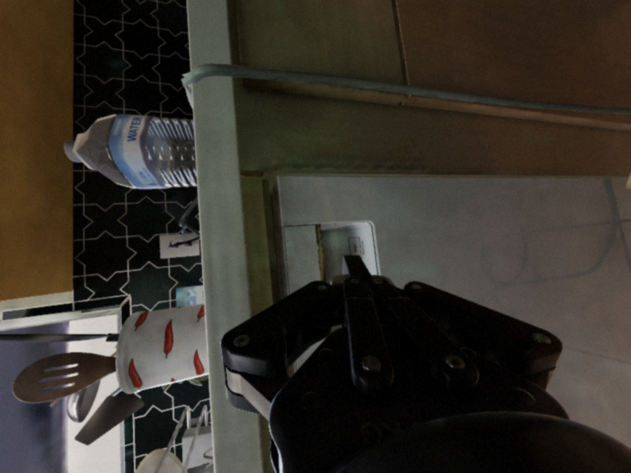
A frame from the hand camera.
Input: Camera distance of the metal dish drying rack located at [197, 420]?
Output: 0.582 m
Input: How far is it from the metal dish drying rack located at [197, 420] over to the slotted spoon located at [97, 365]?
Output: 0.336 m
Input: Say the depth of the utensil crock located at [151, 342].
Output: 0.390 m
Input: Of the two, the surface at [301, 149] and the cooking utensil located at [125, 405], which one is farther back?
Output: the cooking utensil located at [125, 405]
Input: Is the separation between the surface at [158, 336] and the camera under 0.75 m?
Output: yes
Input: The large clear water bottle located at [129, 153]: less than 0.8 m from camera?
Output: yes
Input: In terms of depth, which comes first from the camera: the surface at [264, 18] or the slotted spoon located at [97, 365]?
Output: the surface at [264, 18]
